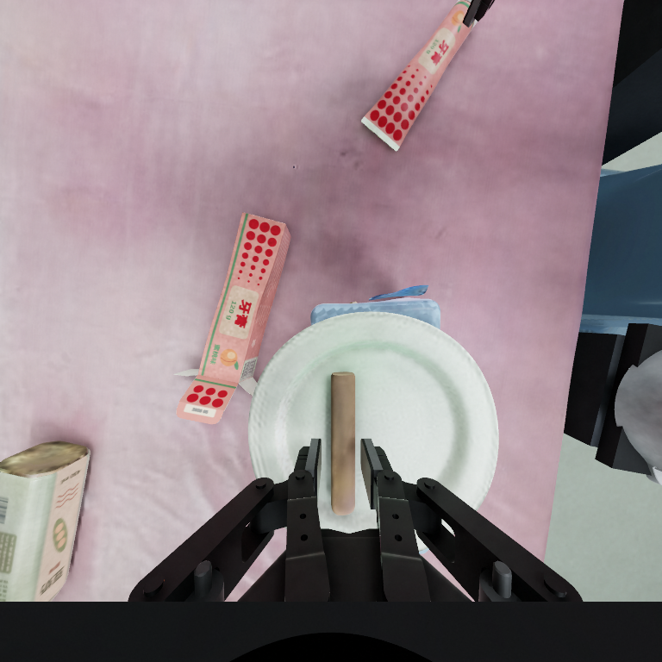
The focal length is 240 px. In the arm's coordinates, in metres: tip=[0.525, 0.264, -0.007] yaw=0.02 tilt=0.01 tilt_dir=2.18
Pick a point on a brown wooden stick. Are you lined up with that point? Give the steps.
Brown wooden stick: pixel (347, 429)
Going straight down, the gripper lands at: (340, 448)
Gap right in the image ≈ 0.005 m
Gap up in the image ≈ 0.014 m
Image right, in the arm's axes = (cos(yaw), sin(yaw)) = (cos(0.02), sin(0.02)) = (1.000, 0.020)
Image up, in the arm's axes = (-sin(yaw), cos(yaw)) = (-0.020, 1.000)
Move = gap right × image right + gap up × image up = 0.005 × (1.000, 0.020) + 0.014 × (-0.020, 1.000) = (0.005, 0.014) m
Goal = tip + move = (0.525, 0.264) + (0.005, 0.014) = (0.530, 0.278) m
Distance to move = √(0.005² + 0.014²) = 0.015 m
Lined up (within 0.02 m)? 0.015 < 0.02, so yes
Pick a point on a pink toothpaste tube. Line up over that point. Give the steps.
Pink toothpaste tube: pixel (390, 106)
Going straight down, the gripper lands at: (340, 448)
Gap right in the image ≈ 0.058 m
Gap up in the image ≈ 0.325 m
Image right, in the arm's axes = (cos(yaw), sin(yaw)) = (cos(0.02), sin(0.02)) = (1.000, 0.020)
Image up, in the arm's axes = (-sin(yaw), cos(yaw)) = (-0.020, 1.000)
Move = gap right × image right + gap up × image up = 0.058 × (1.000, 0.020) + 0.325 × (-0.020, 1.000) = (0.052, 0.326) m
Goal = tip + move = (0.525, 0.264) + (0.052, 0.326) = (0.577, 0.590) m
Distance to move = √(0.052² + 0.326²) = 0.330 m
Already lined up (within 0.02 m)? 0.330 ≥ 0.02, so no
